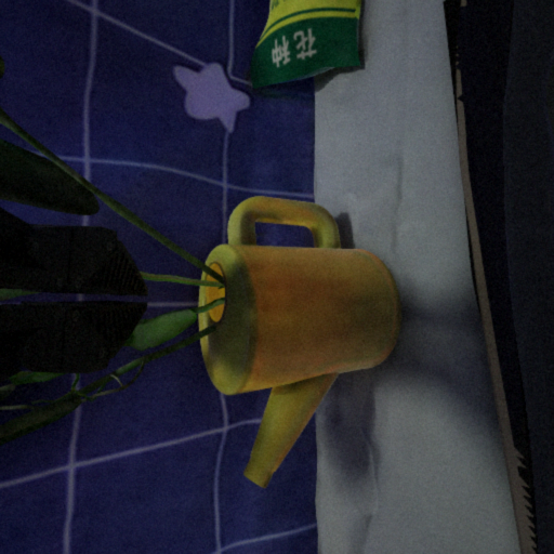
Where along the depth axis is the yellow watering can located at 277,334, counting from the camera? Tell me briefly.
Roughly 7.6 in from the viewpoint.
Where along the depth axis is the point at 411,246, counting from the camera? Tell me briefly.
Roughly 9.2 in from the viewpoint.
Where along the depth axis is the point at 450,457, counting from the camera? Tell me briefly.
Roughly 8.3 in from the viewpoint.
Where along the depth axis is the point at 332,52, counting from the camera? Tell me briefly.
Roughly 10.9 in from the viewpoint.
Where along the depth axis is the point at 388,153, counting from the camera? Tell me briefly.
Roughly 9.8 in from the viewpoint.
